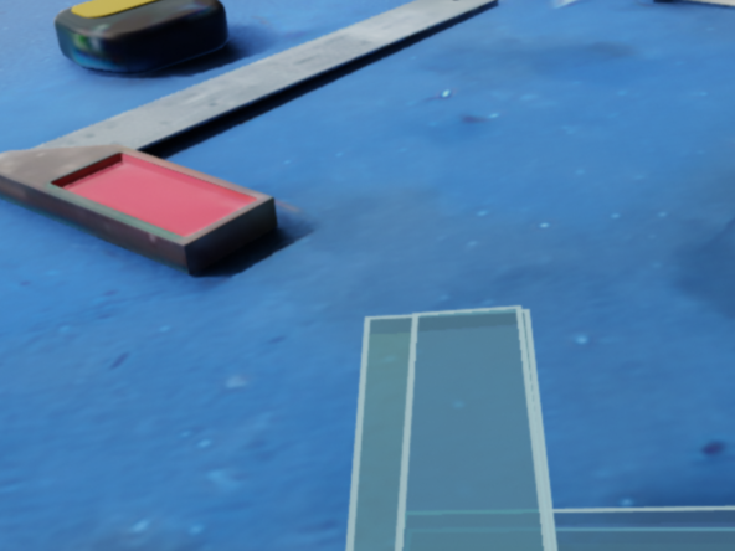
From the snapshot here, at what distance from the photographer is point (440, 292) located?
362mm

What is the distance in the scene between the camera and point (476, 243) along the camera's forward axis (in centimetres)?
38.9

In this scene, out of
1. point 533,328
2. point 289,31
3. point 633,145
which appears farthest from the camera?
point 289,31

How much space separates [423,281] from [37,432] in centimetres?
12.9

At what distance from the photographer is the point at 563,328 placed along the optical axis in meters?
0.338

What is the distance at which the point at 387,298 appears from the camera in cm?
36.1

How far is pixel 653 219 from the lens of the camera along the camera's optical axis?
395 millimetres

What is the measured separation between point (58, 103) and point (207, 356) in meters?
0.242

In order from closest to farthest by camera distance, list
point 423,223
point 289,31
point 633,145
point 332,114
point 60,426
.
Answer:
point 60,426 → point 423,223 → point 633,145 → point 332,114 → point 289,31

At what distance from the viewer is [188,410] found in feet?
1.042

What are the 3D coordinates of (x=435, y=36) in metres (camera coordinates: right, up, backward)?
(0.036, 0.126, -0.587)

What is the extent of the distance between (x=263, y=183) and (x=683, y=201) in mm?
163

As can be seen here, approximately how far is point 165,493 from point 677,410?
138 millimetres

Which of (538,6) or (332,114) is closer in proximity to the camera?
(332,114)

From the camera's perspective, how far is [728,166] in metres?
0.428

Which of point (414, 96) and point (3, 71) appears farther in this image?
point (3, 71)

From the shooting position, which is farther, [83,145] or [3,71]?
[3,71]

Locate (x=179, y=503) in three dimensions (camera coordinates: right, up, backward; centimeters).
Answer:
(-4.7, -5.7, -28.3)

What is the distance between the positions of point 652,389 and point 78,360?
0.561 ft

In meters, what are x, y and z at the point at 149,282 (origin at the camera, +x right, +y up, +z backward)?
(-0.073, -0.002, -0.382)

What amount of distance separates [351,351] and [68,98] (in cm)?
26.7

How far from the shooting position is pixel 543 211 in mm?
406

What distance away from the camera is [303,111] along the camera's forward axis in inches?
20.00
